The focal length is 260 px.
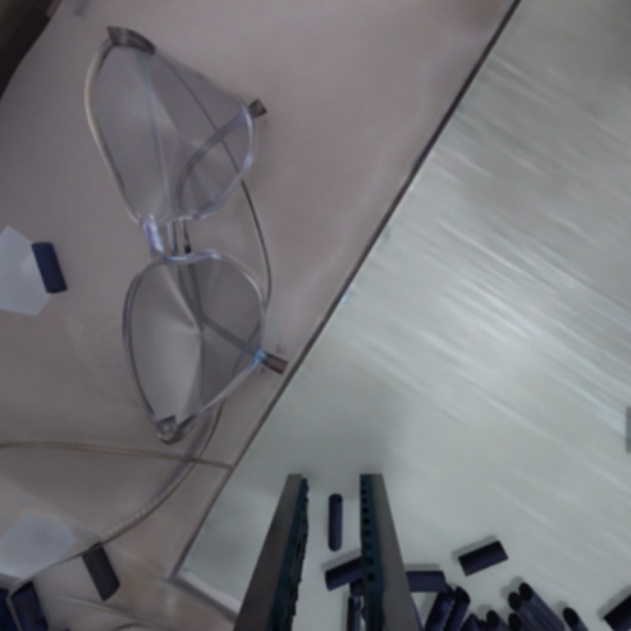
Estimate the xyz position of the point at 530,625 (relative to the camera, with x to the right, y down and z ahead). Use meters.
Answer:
(0.095, 0.127, 0.118)

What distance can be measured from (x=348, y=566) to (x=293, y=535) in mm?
59

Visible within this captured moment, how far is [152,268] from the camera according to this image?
9.2 cm

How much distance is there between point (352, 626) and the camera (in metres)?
0.130

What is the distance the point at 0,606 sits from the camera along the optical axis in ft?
0.499

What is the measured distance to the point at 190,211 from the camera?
9.6 cm

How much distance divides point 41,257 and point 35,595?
147 mm

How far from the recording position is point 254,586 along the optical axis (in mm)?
78

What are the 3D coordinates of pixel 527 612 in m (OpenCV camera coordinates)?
(0.094, 0.122, 0.118)

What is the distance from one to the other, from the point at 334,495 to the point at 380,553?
0.164 ft

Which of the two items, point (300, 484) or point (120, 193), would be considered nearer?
point (120, 193)

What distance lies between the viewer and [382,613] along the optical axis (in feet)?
0.234

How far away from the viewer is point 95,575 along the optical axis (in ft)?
0.461

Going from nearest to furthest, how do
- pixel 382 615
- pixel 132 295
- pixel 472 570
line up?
pixel 382 615
pixel 132 295
pixel 472 570

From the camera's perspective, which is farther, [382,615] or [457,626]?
[457,626]

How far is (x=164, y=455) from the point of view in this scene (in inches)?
5.12

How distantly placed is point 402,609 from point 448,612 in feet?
0.285
